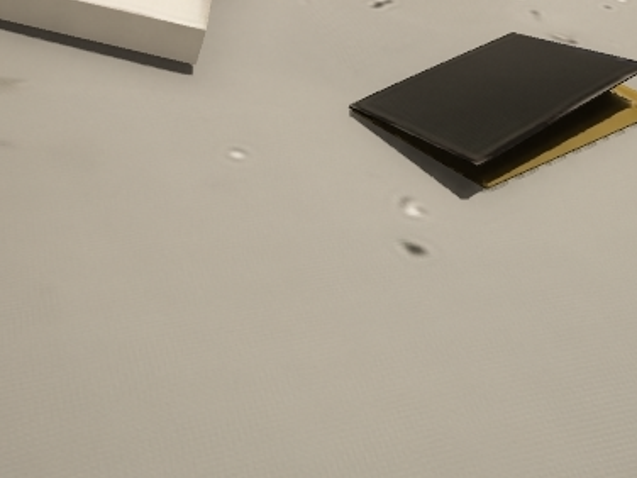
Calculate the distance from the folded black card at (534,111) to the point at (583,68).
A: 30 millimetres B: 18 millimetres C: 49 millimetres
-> A
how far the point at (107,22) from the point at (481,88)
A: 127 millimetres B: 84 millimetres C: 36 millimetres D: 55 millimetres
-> B
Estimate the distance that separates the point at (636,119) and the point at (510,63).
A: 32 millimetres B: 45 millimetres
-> A
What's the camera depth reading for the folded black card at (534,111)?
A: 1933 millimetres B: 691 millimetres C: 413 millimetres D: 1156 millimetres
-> C
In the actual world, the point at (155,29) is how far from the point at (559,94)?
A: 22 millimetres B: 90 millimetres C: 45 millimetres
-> B
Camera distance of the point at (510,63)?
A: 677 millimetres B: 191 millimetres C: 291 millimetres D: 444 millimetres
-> D
